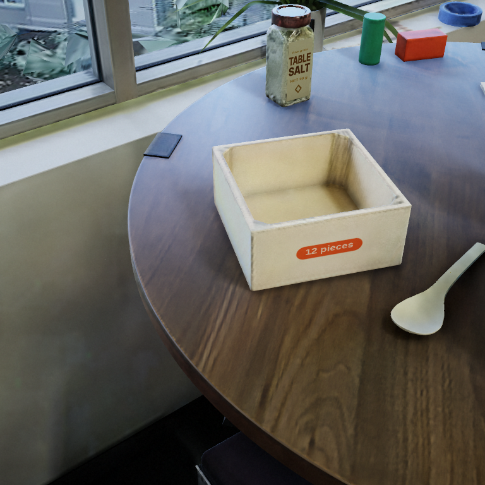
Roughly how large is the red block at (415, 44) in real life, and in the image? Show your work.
Real size ≈ 6.7 cm
Opposite edges: (395, 47), (446, 42)
Apparent size = √((446 - 395)² + (47 - 42)²) = 51 px
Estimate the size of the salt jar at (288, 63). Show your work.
Real size ≈ 9.0 cm
Opposite edges: (287, 106), (290, 28)
Apparent size = √((290 - 287)² + (106 - 28)²) = 78 px
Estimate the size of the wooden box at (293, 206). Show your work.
Real size ≈ 15.3 cm
Opposite edges: (221, 220), (398, 188)
Apparent size = √((398 - 221)² + (220 - 188)²) = 180 px
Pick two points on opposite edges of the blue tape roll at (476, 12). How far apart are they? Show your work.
Real size ≈ 9.7 cm
Opposite edges: (438, 10), (481, 18)
Apparent size = √((481 - 438)² + (18 - 10)²) = 44 px
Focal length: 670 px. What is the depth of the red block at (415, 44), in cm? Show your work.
Depth = focal length · real size / apparent size = 670 · 6.7 / 51 = 88.0 cm
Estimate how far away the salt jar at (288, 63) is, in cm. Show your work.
Depth = focal length · real size / apparent size = 670 · 9.0 / 78 = 77.3 cm
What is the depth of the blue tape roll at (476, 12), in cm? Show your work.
Depth = focal length · real size / apparent size = 670 · 9.7 / 44 = 147.7 cm
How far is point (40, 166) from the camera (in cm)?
107.4
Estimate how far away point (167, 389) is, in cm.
156.4
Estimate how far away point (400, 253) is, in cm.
55.7
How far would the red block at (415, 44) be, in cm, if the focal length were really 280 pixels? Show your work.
Depth = focal length · real size / apparent size = 280 · 6.7 / 51 = 36.8 cm
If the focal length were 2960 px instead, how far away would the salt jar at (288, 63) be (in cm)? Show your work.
Depth = focal length · real size / apparent size = 2960 · 9.0 / 78 = 341.5 cm
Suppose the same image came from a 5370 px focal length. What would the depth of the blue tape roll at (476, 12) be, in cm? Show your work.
Depth = focal length · real size / apparent size = 5370 · 9.7 / 44 = 1183.8 cm
